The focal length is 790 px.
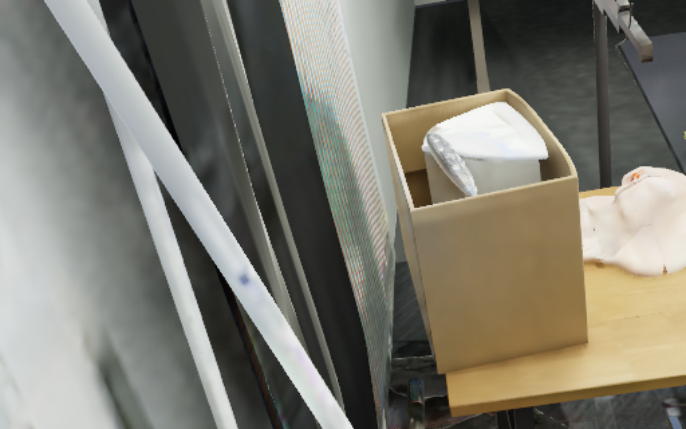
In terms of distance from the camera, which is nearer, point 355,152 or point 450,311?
point 450,311

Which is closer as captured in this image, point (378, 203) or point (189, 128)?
point (189, 128)

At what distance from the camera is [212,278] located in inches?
47.57

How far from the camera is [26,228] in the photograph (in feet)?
2.44

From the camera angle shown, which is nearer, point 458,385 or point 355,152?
point 458,385

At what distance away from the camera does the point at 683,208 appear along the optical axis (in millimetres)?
1436

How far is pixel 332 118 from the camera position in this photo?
221.1 cm

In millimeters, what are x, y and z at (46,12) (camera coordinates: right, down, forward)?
(-311, -211, 826)

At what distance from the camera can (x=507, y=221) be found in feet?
3.81

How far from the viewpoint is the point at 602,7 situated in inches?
79.47

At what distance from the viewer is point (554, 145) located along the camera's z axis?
1.25 metres

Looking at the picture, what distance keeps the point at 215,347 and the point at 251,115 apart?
0.36 metres

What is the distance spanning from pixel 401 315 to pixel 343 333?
1.59 m

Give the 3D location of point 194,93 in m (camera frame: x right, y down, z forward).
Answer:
(-0.151, -0.124, 0.805)

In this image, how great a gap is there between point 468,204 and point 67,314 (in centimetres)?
58.8

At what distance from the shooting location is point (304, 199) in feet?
4.08

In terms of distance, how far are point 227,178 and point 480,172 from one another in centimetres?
53.8
